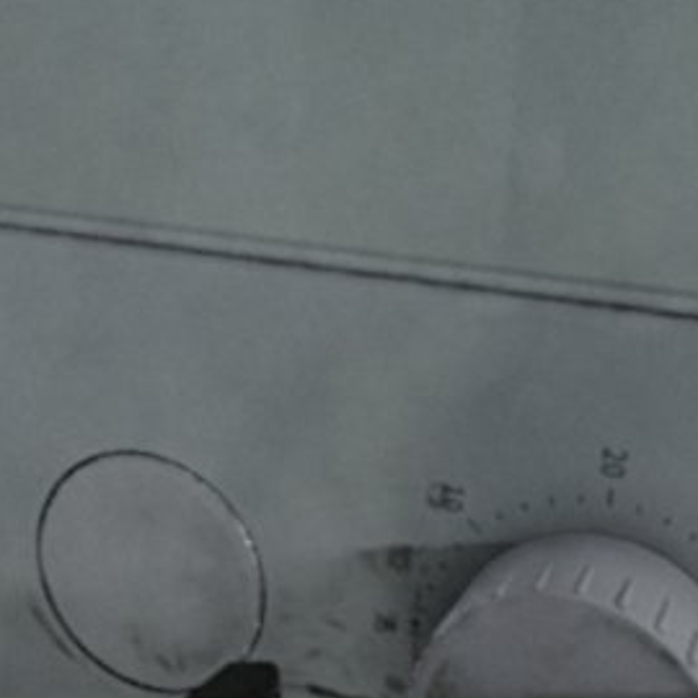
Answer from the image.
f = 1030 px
| the point at (634, 554) camera depth | 5 inches |
| estimated depth of the point at (187, 316) | 6 inches |
| the point at (50, 71) to the point at (513, 277) straight line | 3 inches |
| the point at (264, 29) camera depth | 5 inches |
| camera range to the point at (513, 277) | 5 inches |
| estimated 3D distance, the point at (634, 554) to the point at (264, 29) | 3 inches |
